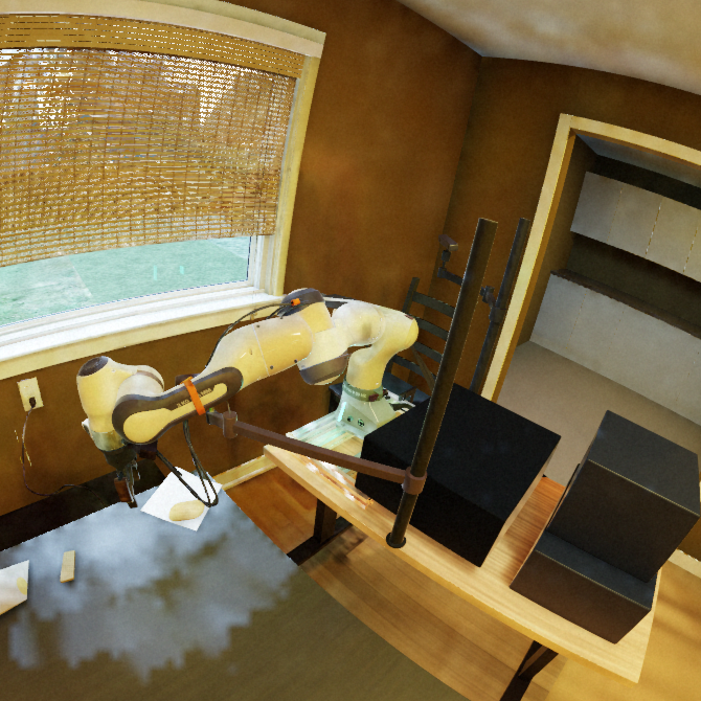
Give me the depth of the point at x=413, y=320.
roughly 46 inches

how far away is the point at x=215, y=1 from the camera in this shot
roughly 40 inches

distance from camera to the flat white packet at pixel x=5, y=589?
roughly 24 inches

How do the dark stepped block at pixel x=610, y=549 and the white paper sheet at pixel x=168, y=496 compare, which is closer to the camera?
the dark stepped block

How much distance separates the camera from the point at x=309, y=567?
roughly 67 inches

Quick one: depth of the point at x=48, y=347?
roughly 45 inches

